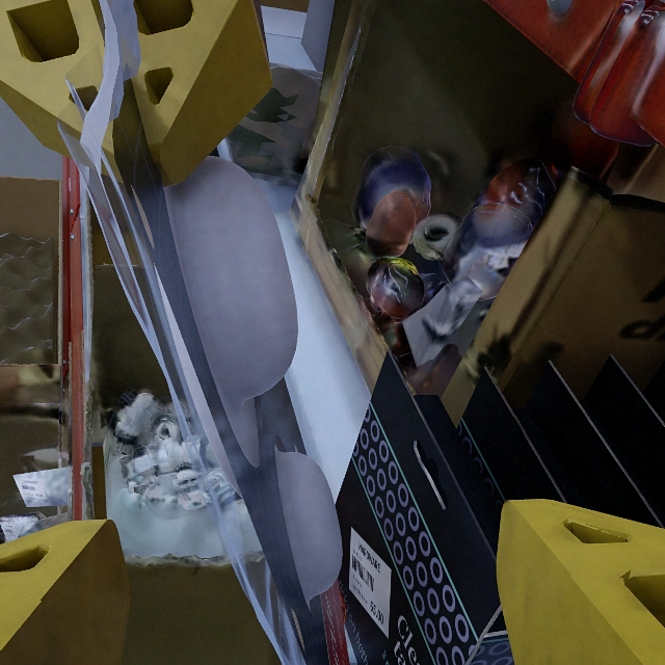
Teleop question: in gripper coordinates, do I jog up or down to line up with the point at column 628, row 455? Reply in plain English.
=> To aim directly at the point at column 628, row 455, the end effector must shift, in its own frame, down.
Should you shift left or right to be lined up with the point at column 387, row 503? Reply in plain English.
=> With the gripper as reference, the point at column 387, row 503 sits to the right.
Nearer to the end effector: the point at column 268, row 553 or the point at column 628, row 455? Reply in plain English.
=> Given the point at column 628, row 455 and the point at column 268, row 553, the closer one to the gripper is the point at column 268, row 553.
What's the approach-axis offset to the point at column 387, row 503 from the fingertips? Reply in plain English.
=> For the fingertips to be even with the point at column 387, row 503, the arm must advance 0.19 meters.
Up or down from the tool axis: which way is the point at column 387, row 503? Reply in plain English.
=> For pointing at the point at column 387, row 503, the required vertical shift in the gripper frame is down.
